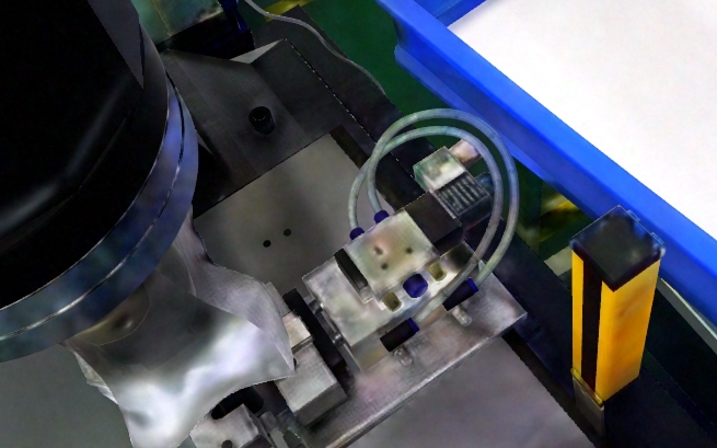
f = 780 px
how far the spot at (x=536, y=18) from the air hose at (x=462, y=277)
~31.2 cm
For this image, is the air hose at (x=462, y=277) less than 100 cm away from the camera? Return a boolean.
True
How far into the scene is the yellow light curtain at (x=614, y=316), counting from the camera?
~38.5 cm
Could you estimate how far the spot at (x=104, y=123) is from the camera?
~24.5 cm
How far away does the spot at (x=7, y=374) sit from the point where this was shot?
~63.4 cm
